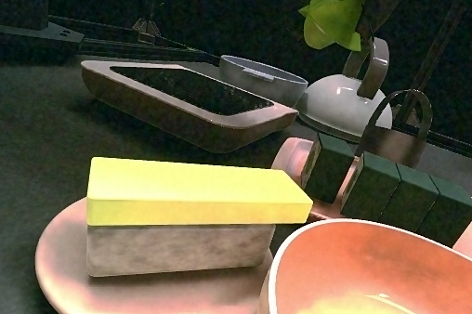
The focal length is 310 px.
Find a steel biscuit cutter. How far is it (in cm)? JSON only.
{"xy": [399, 145], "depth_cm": 27.4}
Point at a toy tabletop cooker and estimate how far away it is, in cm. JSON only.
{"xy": [197, 114], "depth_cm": 20.1}
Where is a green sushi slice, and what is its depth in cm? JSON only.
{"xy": [457, 207], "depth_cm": 17.3}
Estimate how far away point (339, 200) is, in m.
0.220
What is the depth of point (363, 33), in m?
0.173
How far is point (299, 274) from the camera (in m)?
0.123
